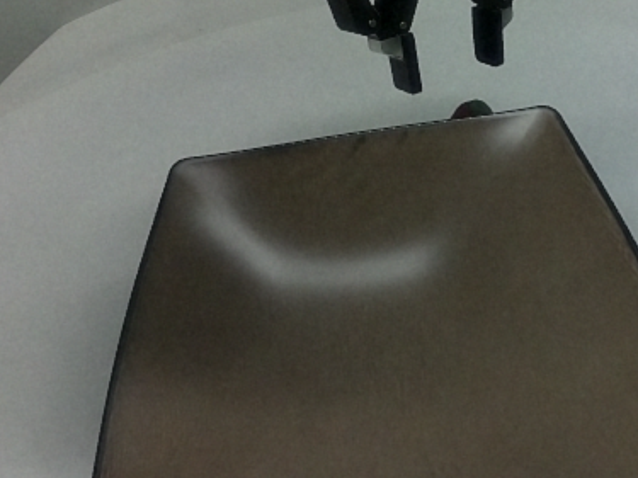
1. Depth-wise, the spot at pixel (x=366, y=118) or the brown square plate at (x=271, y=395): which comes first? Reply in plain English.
Out of the spot at pixel (x=366, y=118) and the brown square plate at (x=271, y=395), closest to the camera is the brown square plate at (x=271, y=395).
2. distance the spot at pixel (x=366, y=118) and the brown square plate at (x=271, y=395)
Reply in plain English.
Measured in 3D, the distance from the spot at pixel (x=366, y=118) to the brown square plate at (x=271, y=395) is 24.6 centimeters.
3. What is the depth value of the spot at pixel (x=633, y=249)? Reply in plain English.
From the viewpoint of this photo, the spot at pixel (x=633, y=249) is 16.0 centimeters away.
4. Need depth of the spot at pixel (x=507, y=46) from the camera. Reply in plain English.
The spot at pixel (x=507, y=46) has a depth from the camera of 42.5 centimeters.
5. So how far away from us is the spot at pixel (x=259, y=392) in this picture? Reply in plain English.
Seen from the camera, the spot at pixel (x=259, y=392) lies at a depth of 18.6 centimeters.
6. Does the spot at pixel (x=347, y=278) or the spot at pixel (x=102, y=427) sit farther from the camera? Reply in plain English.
Given the spot at pixel (x=347, y=278) and the spot at pixel (x=102, y=427), the farther one from the lens is the spot at pixel (x=347, y=278).
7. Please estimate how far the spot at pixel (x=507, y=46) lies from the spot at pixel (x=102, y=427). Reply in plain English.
The actual distance between the spot at pixel (x=507, y=46) and the spot at pixel (x=102, y=427) is close to 45.3 centimeters.
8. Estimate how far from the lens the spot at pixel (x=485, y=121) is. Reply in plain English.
The spot at pixel (x=485, y=121) has a depth from the camera of 23.3 centimeters.
